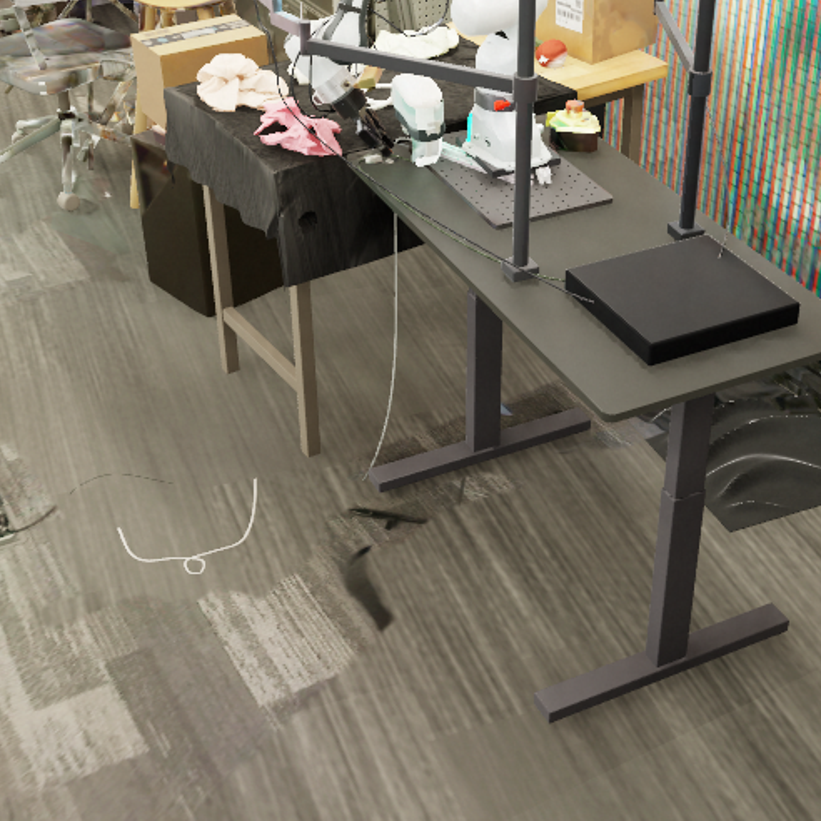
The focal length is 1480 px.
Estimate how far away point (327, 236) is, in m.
3.637
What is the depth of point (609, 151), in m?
3.566
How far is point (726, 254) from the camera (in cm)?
304.0
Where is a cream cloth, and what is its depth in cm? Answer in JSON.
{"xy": [239, 80], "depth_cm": 386.6}
